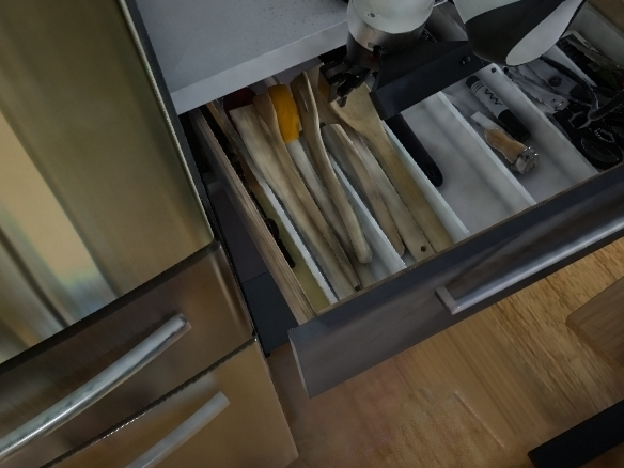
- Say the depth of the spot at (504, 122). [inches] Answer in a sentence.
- Seen from the camera, the spot at (504, 122) lies at a depth of 40.6 inches.
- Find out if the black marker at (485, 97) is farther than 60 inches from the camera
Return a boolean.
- False
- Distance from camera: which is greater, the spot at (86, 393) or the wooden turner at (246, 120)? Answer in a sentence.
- Between the wooden turner at (246, 120) and the spot at (86, 393), the one that lies farther from the camera is the wooden turner at (246, 120).
